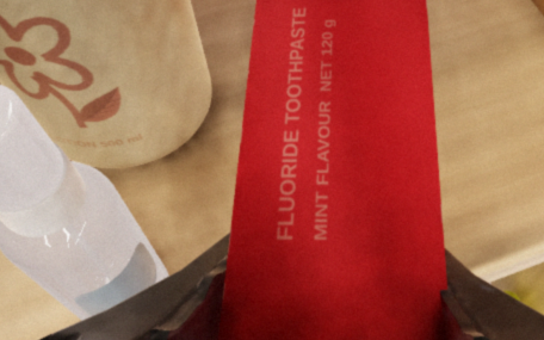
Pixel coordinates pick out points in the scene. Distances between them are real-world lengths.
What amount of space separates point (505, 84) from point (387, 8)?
139mm

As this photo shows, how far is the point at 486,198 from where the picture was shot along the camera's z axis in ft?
0.726

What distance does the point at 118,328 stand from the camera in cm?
8.3

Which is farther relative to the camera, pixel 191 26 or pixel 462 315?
pixel 191 26

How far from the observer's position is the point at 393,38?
129 millimetres

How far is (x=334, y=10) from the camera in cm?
13.5

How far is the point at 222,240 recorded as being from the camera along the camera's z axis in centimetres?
13.4

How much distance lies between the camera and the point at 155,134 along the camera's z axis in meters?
0.224

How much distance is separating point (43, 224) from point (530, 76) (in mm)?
206

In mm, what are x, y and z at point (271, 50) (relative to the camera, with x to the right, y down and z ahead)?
(0, -26, 131)

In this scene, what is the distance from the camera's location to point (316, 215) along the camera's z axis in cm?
10.9

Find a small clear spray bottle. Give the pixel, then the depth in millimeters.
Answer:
[81, 249], 150 millimeters

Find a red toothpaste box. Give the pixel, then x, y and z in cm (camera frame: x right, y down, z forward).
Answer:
[375,322], at (1.8, 2.6, 9.7)

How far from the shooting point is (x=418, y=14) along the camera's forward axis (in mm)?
132

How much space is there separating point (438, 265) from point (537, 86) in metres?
0.178

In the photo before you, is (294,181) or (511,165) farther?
(511,165)

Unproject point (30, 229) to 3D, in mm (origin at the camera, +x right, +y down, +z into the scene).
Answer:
(-57, 14, 143)

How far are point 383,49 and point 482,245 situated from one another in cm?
11.4

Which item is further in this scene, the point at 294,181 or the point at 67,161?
the point at 67,161
